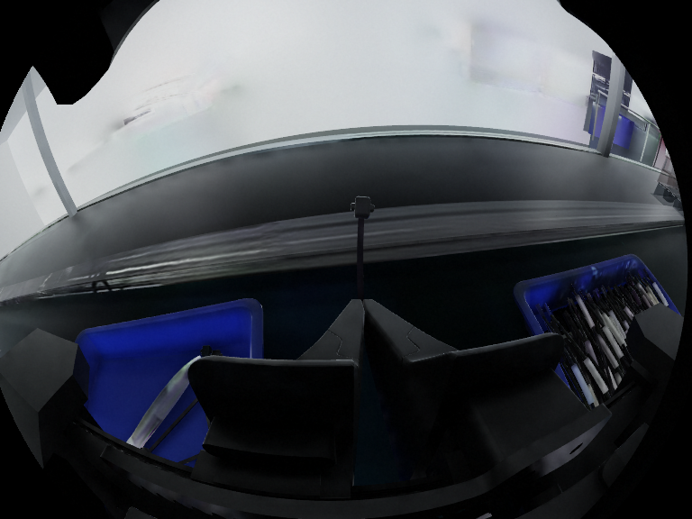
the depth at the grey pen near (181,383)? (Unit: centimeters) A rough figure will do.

roughly 14 cm

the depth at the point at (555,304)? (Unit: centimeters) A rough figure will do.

roughly 16 cm

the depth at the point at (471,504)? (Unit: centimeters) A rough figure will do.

roughly 2 cm

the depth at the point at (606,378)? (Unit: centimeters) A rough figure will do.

roughly 9 cm

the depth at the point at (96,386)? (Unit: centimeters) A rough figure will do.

roughly 14 cm

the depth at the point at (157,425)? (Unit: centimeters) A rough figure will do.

roughly 12 cm

